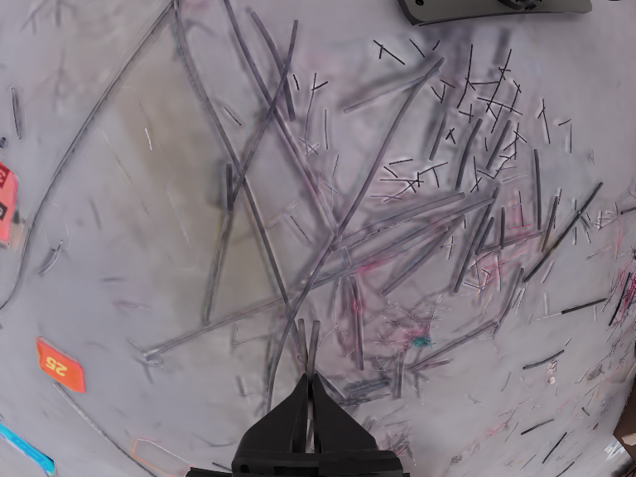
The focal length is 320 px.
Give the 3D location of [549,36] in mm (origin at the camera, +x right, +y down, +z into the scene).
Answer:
(195, -171, 178)

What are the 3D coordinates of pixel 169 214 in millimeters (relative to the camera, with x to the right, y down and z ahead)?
(-105, -17, 207)

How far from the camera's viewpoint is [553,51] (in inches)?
7.18

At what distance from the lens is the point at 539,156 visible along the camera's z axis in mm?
206

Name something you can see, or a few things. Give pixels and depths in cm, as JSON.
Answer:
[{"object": "flat blue scrap", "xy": [26, 447], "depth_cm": 29.0}, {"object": "orange tag", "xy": [68, 375], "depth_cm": 24.3}, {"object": "long thin strand", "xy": [74, 142], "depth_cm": 18.5}]

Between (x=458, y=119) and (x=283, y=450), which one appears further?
(x=458, y=119)

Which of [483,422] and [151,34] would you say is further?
[483,422]

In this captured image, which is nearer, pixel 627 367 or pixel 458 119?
pixel 458 119

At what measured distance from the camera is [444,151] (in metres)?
0.204

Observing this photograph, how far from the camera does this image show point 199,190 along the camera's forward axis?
0.671 feet

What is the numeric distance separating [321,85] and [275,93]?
0.030 meters

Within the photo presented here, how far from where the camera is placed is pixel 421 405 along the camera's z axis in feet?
0.868

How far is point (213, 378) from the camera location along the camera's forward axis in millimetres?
246

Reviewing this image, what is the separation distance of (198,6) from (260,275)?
0.200 metres

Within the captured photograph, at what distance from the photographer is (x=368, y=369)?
0.248m

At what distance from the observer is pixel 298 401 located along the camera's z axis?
139mm

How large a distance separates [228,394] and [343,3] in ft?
1.057

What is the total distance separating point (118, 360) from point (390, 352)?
0.808 feet
